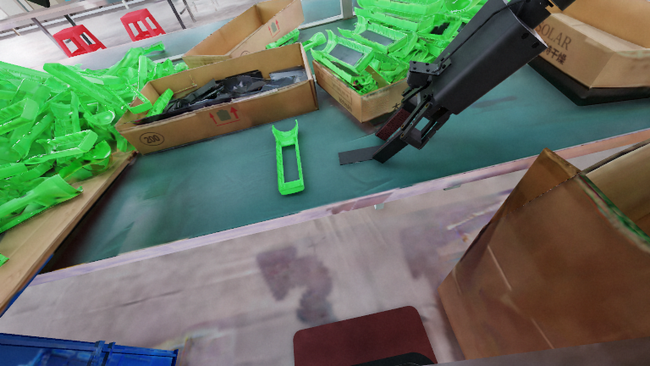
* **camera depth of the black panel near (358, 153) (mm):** 416
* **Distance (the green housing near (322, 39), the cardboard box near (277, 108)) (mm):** 432
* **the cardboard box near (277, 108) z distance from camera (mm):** 505
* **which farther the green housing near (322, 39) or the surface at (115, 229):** green housing near (322, 39)
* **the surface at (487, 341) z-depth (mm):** 597
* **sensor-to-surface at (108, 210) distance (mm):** 433
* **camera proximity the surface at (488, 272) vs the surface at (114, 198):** surface at (114, 198)
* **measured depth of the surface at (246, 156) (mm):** 468
